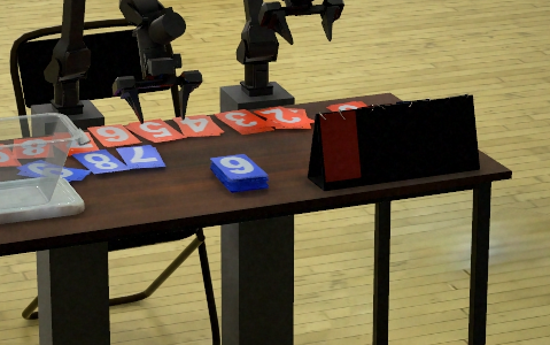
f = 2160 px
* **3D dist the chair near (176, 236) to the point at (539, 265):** 1.3 m
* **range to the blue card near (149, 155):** 4.6 m
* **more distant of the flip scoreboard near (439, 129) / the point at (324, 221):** the point at (324, 221)
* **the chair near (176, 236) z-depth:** 5.4 m
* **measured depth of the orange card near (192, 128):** 4.8 m
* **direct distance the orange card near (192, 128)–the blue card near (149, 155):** 0.2 m
